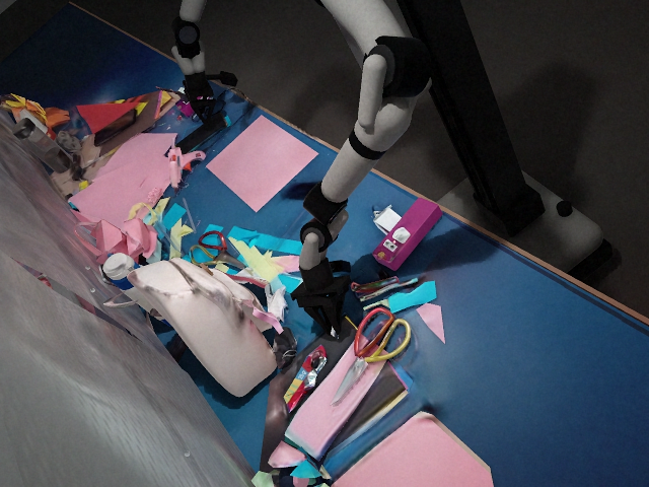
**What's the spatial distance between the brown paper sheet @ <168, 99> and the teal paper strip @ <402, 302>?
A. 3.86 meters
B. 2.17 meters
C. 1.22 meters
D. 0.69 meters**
C

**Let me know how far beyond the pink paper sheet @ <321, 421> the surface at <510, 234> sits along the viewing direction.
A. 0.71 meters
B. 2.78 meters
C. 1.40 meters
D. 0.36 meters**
A

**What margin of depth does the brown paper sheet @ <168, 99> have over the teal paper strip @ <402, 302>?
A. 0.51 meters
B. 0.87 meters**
B

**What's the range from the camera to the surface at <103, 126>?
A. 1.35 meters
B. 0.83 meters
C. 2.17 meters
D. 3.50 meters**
C

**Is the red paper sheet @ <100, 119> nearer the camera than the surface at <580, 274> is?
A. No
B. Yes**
A

